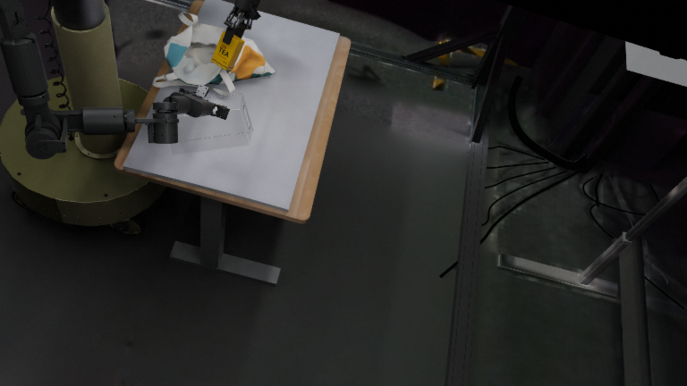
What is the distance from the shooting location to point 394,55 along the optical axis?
3404 millimetres

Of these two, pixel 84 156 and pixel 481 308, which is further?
pixel 481 308

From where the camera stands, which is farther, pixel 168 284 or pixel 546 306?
pixel 546 306

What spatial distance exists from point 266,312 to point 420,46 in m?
1.643

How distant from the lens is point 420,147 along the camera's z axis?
3.175 m

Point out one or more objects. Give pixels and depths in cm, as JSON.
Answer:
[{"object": "yellow drink carton", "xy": [224, 55], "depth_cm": 217.5}, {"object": "white tote bag", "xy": [200, 42], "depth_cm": 235.8}]

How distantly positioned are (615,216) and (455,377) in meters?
1.164

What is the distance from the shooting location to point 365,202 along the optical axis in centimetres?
296.3

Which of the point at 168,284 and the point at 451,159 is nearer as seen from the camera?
the point at 168,284

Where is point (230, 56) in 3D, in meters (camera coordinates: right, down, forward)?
(-0.353, -0.425, 2.169)

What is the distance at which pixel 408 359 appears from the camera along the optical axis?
262.0cm

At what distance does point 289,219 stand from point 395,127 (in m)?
1.212

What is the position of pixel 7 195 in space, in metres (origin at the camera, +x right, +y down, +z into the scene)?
(-1.296, 0.009, 2.687)

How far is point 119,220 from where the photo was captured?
249.0 centimetres

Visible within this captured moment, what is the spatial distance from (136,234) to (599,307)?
6.214ft

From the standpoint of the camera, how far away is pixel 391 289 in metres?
2.765

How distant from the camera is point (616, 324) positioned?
9.387 ft

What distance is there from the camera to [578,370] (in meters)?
2.721
